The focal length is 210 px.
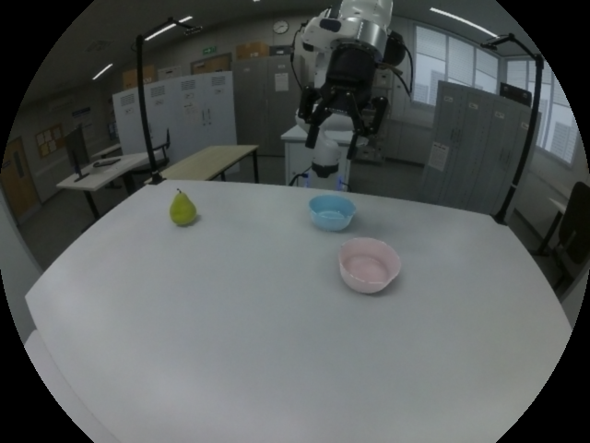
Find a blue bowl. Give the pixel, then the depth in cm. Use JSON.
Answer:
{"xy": [330, 208], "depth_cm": 56.8}

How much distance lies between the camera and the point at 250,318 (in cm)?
30.4

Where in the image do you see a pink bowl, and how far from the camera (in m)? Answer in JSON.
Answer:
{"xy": [379, 265], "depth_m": 0.393}

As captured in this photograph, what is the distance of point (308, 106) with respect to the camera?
0.308 m

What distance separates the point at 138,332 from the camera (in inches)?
9.84

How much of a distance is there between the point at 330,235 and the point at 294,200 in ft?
0.632

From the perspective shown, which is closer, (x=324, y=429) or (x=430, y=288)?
(x=324, y=429)

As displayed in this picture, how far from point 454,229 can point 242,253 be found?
23.90 inches

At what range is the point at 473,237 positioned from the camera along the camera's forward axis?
0.464 m

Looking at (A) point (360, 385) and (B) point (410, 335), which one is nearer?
(A) point (360, 385)

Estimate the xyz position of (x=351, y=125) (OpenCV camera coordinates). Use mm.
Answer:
(220, -370, 719)

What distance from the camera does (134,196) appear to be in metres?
0.691

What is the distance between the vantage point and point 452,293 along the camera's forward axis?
32.0cm

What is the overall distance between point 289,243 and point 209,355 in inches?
11.45

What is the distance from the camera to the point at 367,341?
26.5 centimetres

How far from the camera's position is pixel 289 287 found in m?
0.360

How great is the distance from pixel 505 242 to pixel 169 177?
157.3 centimetres

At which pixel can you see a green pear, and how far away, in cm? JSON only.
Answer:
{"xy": [183, 205], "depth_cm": 49.0}

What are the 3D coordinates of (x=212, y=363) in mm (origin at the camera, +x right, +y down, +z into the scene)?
(-120, 206, 234)

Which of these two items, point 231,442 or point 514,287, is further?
point 514,287
